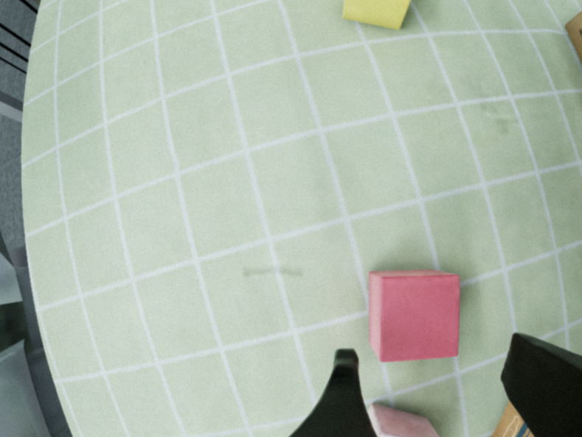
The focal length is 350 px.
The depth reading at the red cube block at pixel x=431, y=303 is 131 millimetres.
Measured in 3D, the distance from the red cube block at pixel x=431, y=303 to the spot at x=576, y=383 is 69 millimetres.
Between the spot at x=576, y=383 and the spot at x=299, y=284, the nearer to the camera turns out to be the spot at x=576, y=383.
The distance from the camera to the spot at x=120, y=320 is 174 millimetres.
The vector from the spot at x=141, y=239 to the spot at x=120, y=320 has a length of 48 millimetres.
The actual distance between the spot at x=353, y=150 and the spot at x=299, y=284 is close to 74 millimetres.
